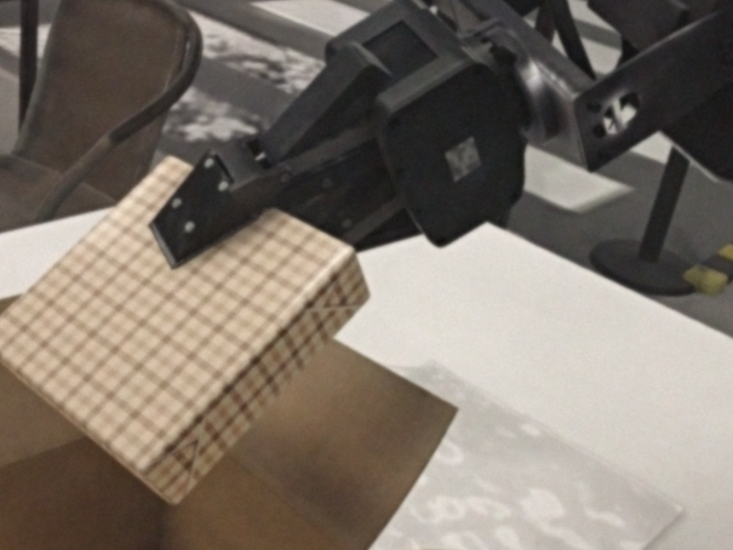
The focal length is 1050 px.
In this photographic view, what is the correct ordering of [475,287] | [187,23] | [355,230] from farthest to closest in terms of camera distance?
1. [187,23]
2. [475,287]
3. [355,230]

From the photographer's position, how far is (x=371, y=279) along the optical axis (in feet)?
2.96

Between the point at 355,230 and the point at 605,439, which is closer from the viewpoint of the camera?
the point at 355,230

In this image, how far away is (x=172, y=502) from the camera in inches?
13.98

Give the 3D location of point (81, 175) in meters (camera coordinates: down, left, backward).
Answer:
(-0.145, 0.412, -1.518)

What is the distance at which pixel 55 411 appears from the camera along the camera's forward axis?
47.9 centimetres

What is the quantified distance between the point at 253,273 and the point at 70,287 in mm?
74

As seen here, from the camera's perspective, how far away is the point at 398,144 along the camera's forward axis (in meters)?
0.37

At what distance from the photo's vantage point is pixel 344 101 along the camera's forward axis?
14.68 inches

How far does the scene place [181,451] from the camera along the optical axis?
0.34 meters

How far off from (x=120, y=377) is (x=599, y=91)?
19.4cm

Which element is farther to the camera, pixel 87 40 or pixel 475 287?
pixel 87 40

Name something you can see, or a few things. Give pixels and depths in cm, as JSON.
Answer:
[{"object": "bigger plaid box", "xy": [97, 361], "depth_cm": 36.6}]

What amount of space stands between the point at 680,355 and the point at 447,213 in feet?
1.71

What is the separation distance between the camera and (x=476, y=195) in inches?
16.13

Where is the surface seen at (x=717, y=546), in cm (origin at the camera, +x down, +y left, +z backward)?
(16.9, -21.8, -65.2)

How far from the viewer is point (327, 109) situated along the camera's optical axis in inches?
14.64

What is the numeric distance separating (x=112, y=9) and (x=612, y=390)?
142.8 cm
